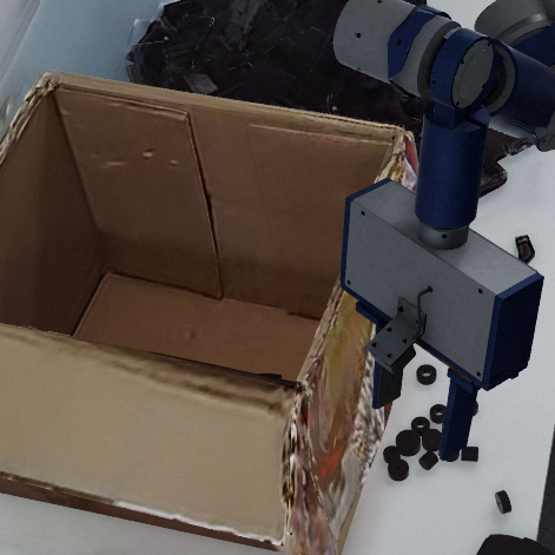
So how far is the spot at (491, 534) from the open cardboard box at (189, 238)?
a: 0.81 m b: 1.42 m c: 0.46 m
c
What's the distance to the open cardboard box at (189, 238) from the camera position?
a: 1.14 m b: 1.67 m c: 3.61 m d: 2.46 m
b
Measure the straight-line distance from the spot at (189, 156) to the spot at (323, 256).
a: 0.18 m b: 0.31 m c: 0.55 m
a
